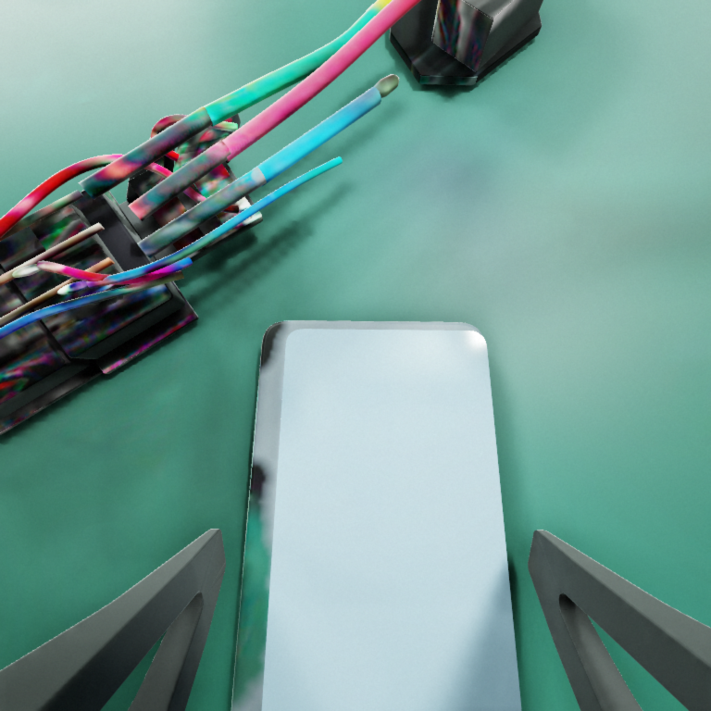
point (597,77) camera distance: 16.1 cm
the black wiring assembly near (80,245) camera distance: 10.1 cm
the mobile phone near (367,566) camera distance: 9.9 cm
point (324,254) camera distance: 13.6 cm
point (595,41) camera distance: 16.8 cm
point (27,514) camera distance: 11.1 cm
